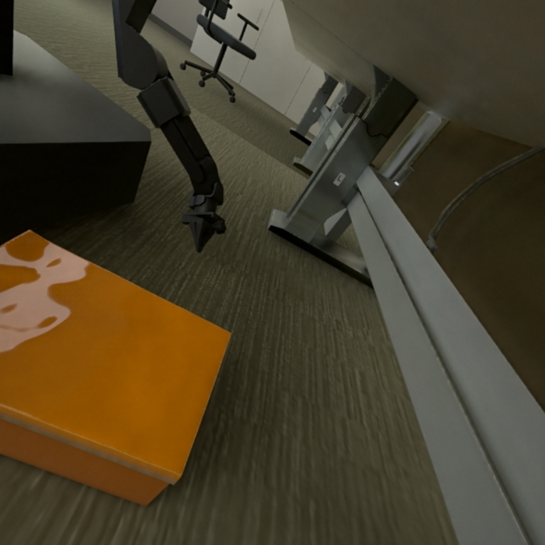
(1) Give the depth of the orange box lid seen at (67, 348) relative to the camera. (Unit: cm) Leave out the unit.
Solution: 39.4
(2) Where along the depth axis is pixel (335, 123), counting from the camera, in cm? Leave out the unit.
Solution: 215.7
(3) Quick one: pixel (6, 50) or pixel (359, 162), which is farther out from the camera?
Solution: pixel (359, 162)
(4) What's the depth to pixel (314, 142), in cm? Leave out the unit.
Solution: 237.5
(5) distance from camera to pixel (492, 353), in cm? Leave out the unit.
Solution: 37.8
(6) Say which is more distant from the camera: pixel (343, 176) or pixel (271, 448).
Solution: pixel (343, 176)
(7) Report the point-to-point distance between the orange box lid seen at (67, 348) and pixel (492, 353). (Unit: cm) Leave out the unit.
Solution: 57.5
